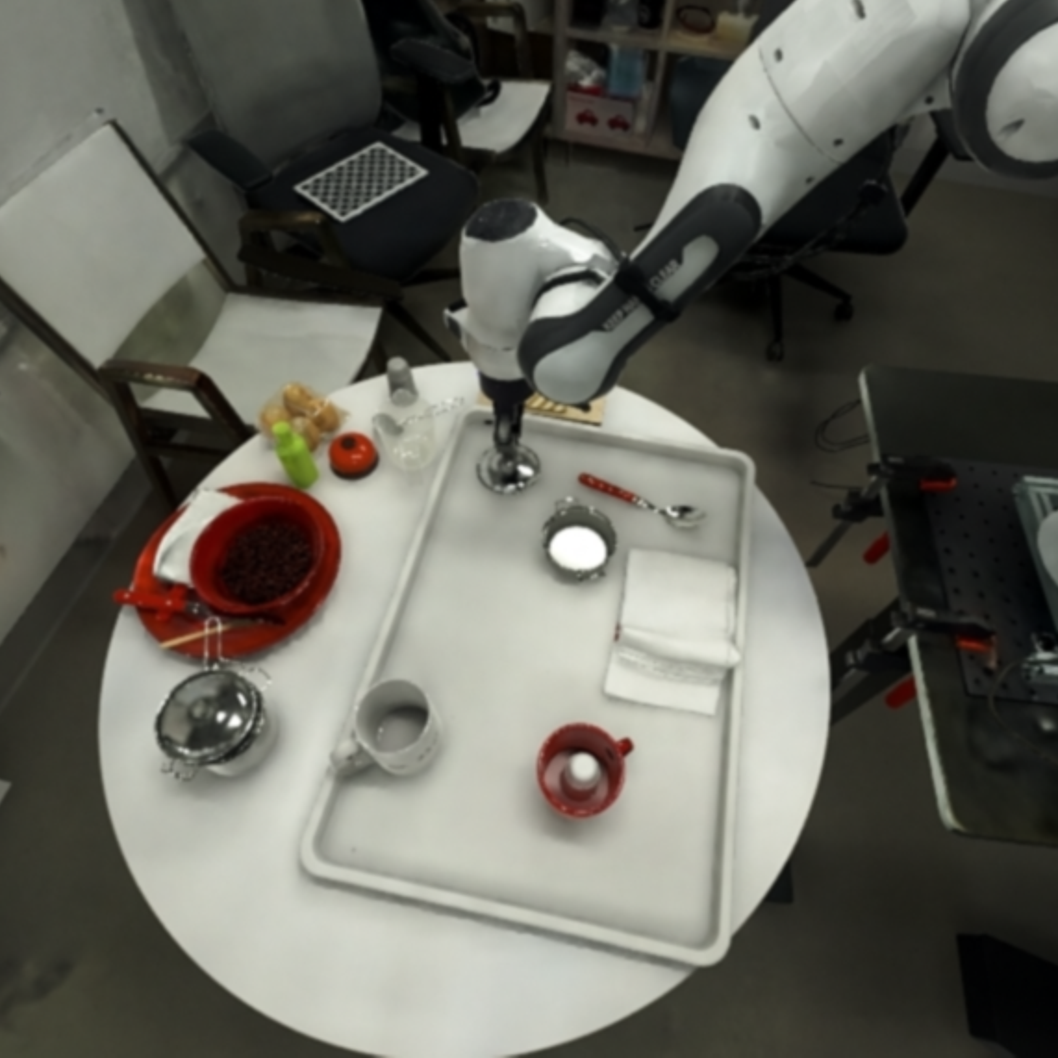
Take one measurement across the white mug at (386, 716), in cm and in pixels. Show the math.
True size ≈ 9.3 cm
Endpoints: (386, 680), (386, 768)
Apparent size = 768 - 680 = 88 px
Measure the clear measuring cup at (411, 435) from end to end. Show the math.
True size ≈ 11.1 cm
Endpoints: (392, 393), (426, 465)
Apparent size = sqrt((426 - 392)^2 + (465 - 393)^2) = 80 px
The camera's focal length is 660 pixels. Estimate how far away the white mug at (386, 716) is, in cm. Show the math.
Depth = focal length * true size / apparent size = 660 * 9.3 / 88 = 69.8 cm
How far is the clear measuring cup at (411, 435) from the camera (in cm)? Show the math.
Depth = focal length * true size / apparent size = 660 * 11.1 / 80 = 91.6 cm
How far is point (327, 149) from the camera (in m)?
1.786
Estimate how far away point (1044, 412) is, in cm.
88.1
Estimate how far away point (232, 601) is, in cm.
82.8
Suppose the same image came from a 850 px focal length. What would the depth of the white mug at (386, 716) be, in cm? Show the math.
Depth = focal length * true size / apparent size = 850 * 9.3 / 88 = 89.8 cm
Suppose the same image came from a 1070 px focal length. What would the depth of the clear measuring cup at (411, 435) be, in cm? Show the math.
Depth = focal length * true size / apparent size = 1070 * 11.1 / 80 = 148.5 cm
